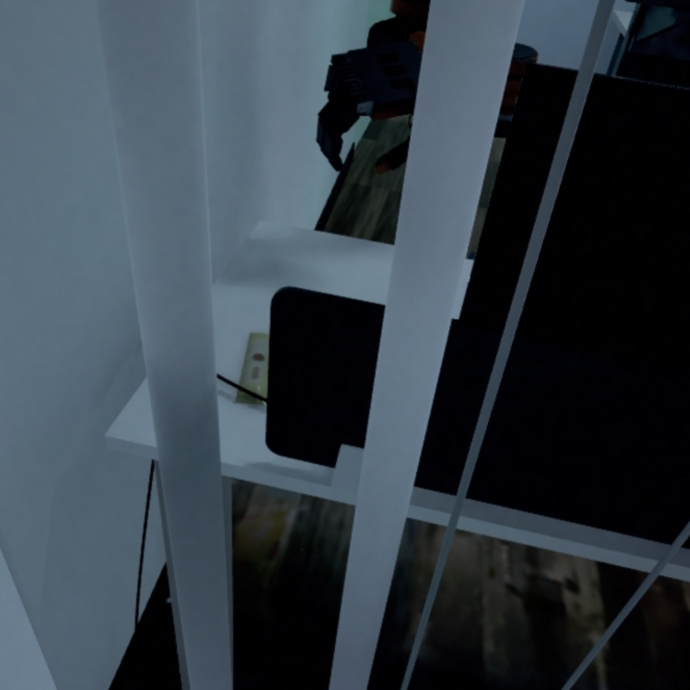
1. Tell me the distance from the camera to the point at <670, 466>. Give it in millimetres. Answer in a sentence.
The point at <670, 466> sits about 665 millimeters away.
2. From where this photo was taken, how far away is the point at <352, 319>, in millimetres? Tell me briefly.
Looks like 630 millimeters.
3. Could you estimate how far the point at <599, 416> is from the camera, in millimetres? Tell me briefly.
643 millimeters from the camera.
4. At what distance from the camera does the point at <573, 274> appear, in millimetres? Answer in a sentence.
The depth is 642 millimeters.
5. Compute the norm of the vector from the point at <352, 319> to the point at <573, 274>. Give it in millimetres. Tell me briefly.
230 millimeters
